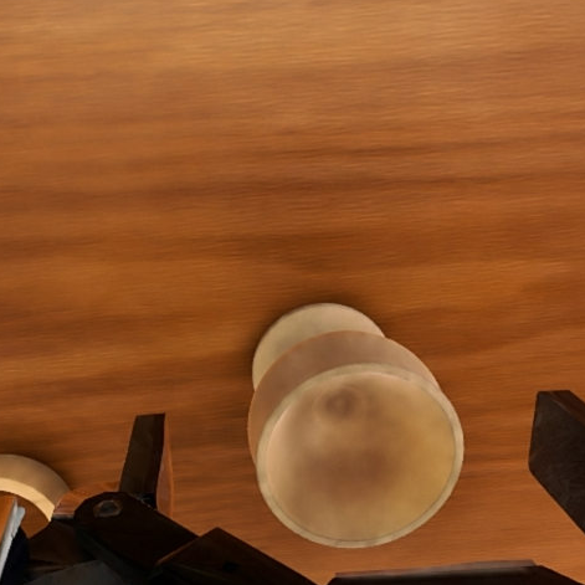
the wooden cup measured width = 4.5 centimetres
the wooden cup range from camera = 17.6 centimetres
